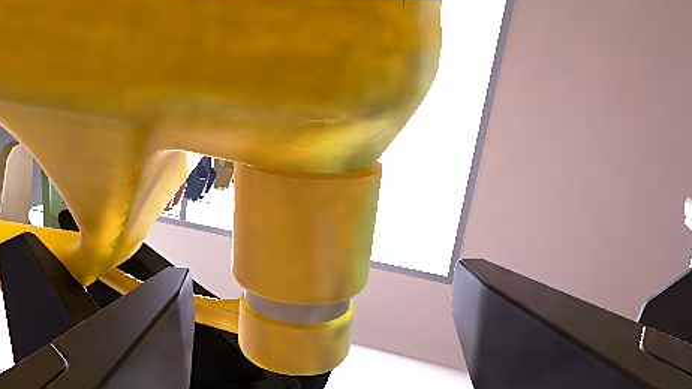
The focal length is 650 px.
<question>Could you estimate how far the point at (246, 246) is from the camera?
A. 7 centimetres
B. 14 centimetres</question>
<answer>B. 14 centimetres</answer>
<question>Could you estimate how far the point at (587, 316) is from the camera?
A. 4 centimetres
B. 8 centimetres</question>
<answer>B. 8 centimetres</answer>
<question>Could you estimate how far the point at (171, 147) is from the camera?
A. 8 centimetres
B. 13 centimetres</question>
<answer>B. 13 centimetres</answer>
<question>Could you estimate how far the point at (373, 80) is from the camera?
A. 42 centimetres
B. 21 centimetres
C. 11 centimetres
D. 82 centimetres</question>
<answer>C. 11 centimetres</answer>
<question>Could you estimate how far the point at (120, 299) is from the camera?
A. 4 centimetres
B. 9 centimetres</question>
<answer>B. 9 centimetres</answer>
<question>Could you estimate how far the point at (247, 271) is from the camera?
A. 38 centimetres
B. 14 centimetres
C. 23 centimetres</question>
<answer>B. 14 centimetres</answer>
